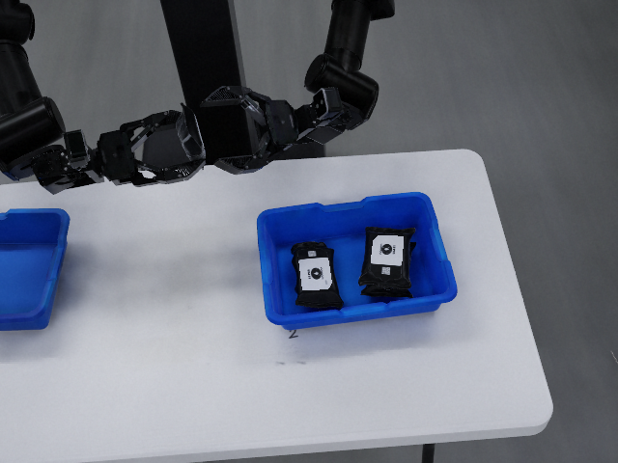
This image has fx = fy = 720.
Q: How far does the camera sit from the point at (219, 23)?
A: 5.4 feet.
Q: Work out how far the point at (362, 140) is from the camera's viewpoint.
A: 8.4 feet.
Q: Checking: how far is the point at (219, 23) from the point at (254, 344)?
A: 2.6 feet.
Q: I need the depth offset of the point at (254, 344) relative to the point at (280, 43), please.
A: -5.5 feet.
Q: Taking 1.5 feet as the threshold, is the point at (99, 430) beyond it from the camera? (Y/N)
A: Y.
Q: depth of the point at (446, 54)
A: 9.3 feet.
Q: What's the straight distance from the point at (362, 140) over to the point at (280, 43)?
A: 2.1 feet.
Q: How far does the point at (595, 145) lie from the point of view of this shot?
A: 8.2 feet.
